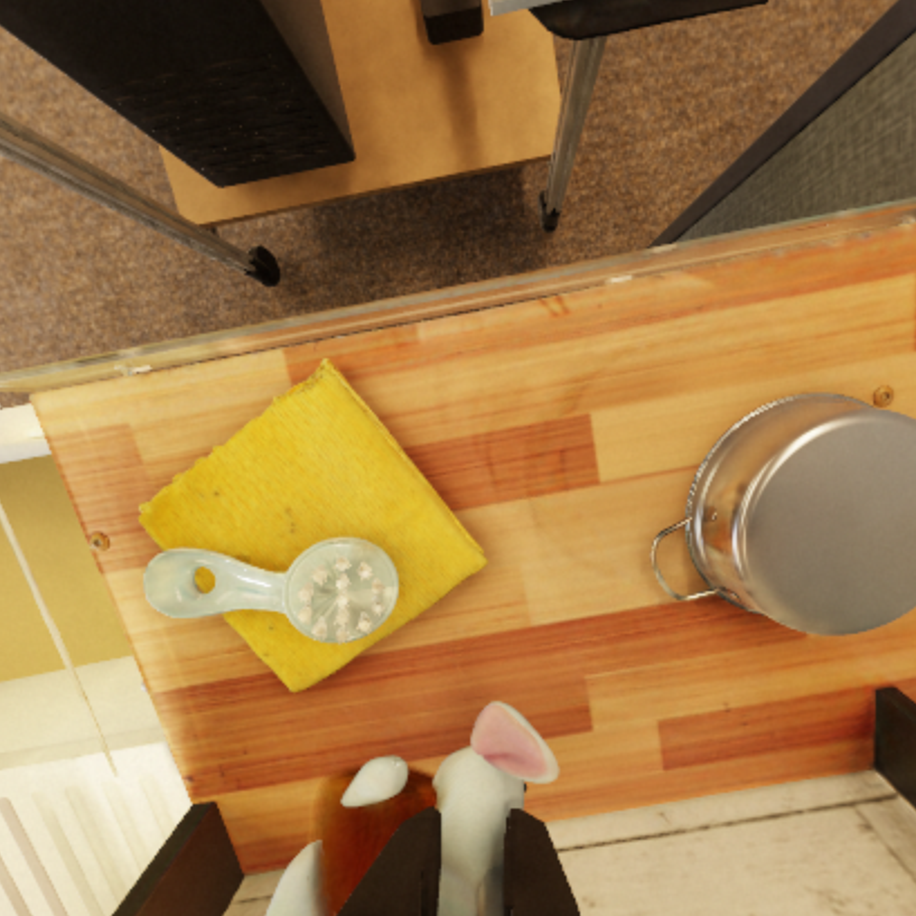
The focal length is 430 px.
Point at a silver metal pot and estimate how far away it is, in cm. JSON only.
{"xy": [845, 549], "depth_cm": 15.2}
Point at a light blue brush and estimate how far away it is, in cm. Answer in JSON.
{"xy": [334, 592], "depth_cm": 15.9}
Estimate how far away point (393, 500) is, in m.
0.17
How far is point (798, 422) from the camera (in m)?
0.15
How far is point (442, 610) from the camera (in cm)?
18.8
